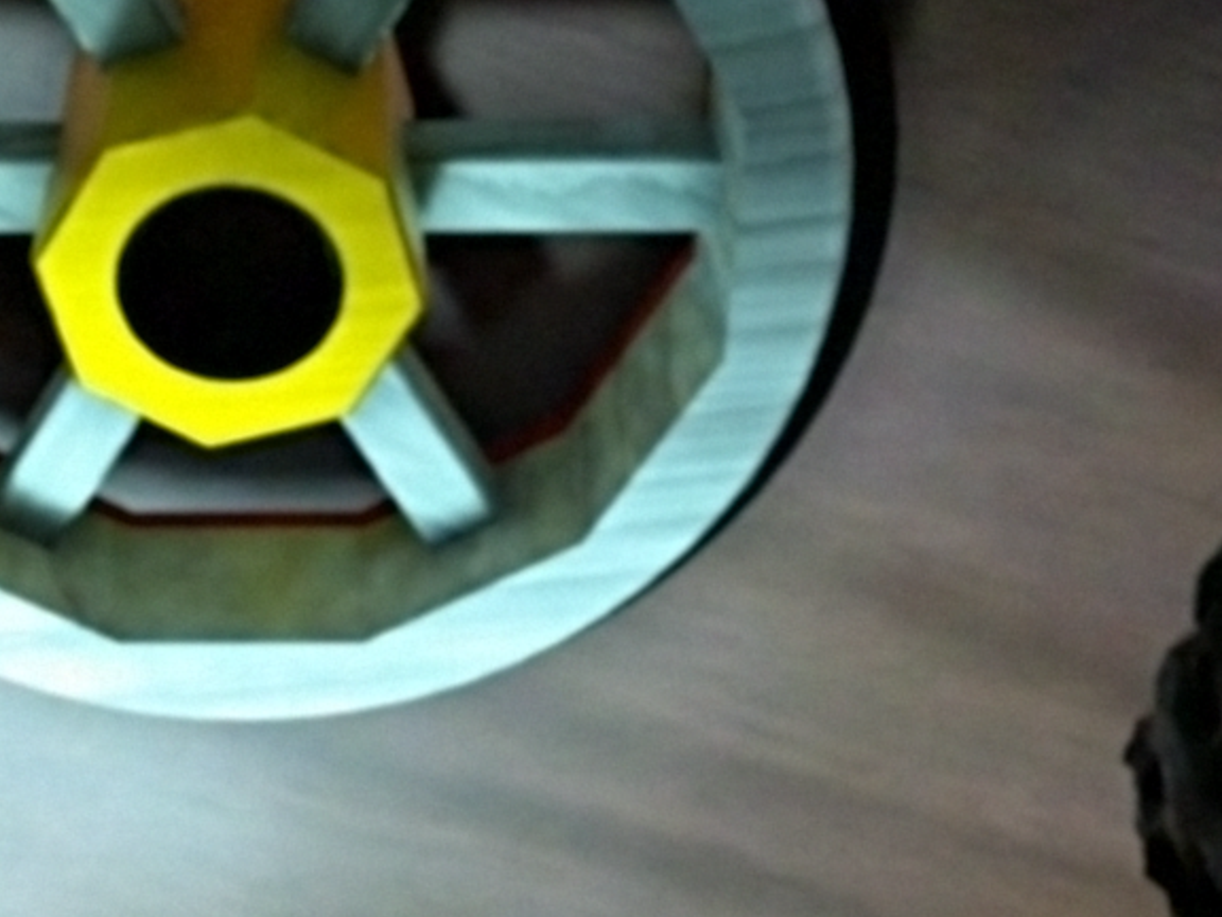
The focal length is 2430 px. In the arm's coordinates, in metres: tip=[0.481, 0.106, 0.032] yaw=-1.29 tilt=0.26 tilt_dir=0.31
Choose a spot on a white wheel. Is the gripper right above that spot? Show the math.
White wheel: pixel (211, 119)
Spot straight below the gripper: (183, 432)
Error right in the picture ≈ 0.002 m
Error up in the picture ≈ 0.018 m
Picture right, in the arm's axes = (cos(yaw), sin(yaw)) = (cos(-1.29), sin(-1.29)) = (0.277, -0.961)
Picture up, in the arm's axes = (-sin(yaw), cos(yaw)) = (0.961, 0.277)
Move = error right · picture right + error up · picture up = 0.002 · (0.277, -0.961) + 0.018 · (0.961, 0.277) = (0.018, 0.003) m
Target = tip + move = (0.481, 0.106) + (0.018, 0.003) = (0.499, 0.109) m
Distance to move = √(0.018² + 0.003²) = 0.018 m
Lined up (within 0.02 m)? 0.018 < 0.02, so yes
